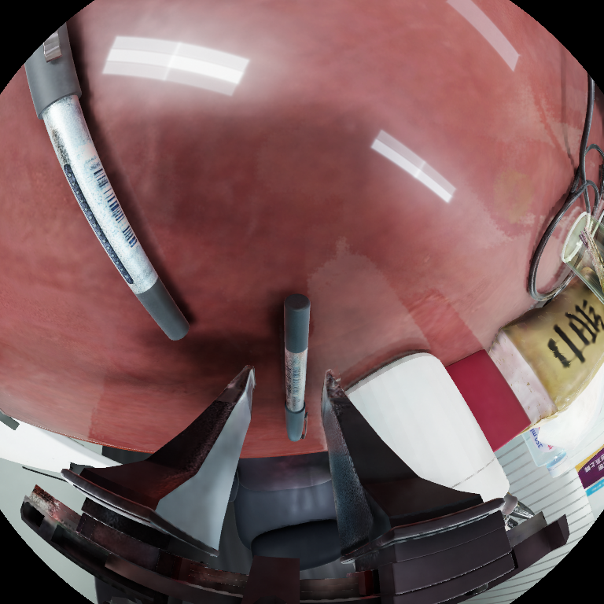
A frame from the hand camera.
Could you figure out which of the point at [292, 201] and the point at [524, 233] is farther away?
point at [524, 233]
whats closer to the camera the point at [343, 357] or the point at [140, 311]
point at [140, 311]
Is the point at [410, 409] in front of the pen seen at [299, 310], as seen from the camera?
No.
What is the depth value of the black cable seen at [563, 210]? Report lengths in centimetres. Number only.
7.8
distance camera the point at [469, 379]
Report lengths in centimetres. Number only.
15.8
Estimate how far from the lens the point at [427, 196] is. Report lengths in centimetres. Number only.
7.2
